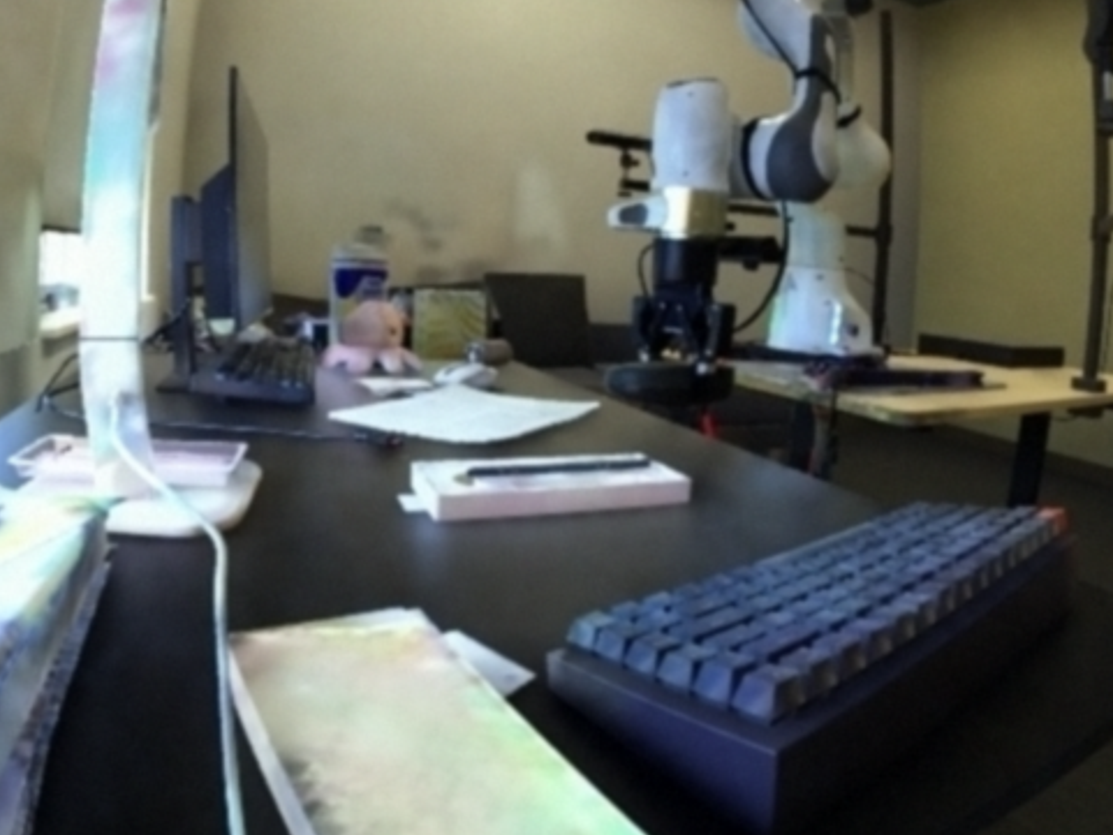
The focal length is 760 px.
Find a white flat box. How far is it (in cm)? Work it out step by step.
Pixel: (623, 491)
Edge pixels: (416, 491), (691, 481)
Size in pixels = sqrt((691 - 416)^2 + (491 - 481)^2) = 275 px
Actual size ≈ 21.3 cm
Distance from the camera = focal length * actual size / size in pixels = 760 * 21.3 / 275 = 58.9 cm
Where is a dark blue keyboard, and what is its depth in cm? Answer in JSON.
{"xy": [843, 637], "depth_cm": 25.1}
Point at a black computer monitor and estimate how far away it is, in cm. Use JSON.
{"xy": [216, 223], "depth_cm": 81.5}
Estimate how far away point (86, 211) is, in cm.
44.2
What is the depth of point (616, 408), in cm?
100.2
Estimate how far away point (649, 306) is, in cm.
86.3
